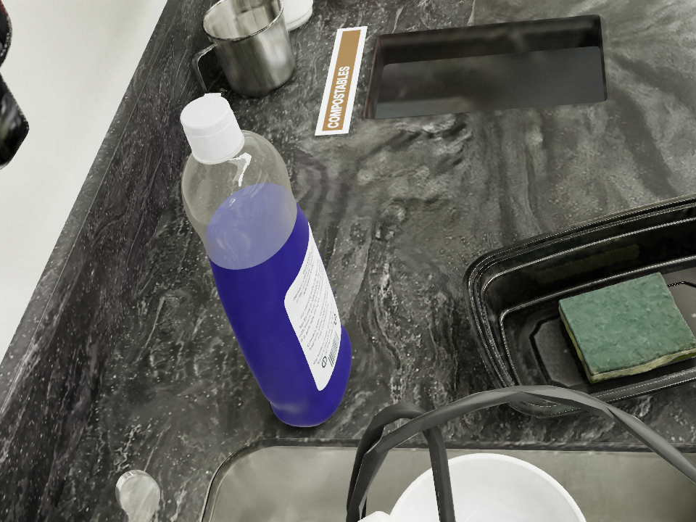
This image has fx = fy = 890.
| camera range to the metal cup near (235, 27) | 96.8 centimetres |
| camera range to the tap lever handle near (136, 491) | 54.8 centimetres |
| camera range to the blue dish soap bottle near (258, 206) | 51.0 centimetres |
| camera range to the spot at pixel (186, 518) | 63.6 centimetres |
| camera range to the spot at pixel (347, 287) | 74.9 centimetres |
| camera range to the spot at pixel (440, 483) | 31.3 centimetres |
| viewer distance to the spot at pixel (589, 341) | 64.0 centimetres |
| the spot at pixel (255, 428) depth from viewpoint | 67.4 centimetres |
